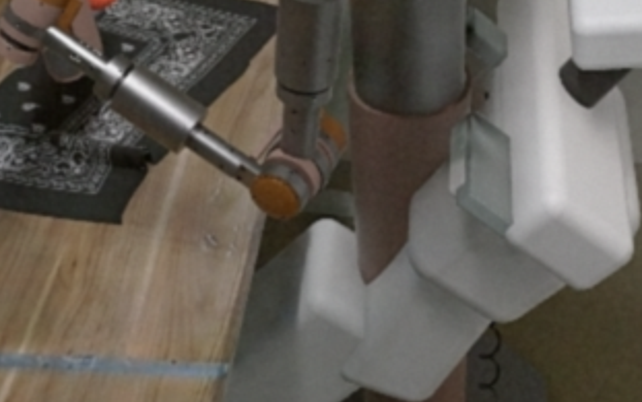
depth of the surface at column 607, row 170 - 1.64m
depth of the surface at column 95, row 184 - 1.59m
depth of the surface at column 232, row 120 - 1.67m
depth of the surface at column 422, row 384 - 2.04m
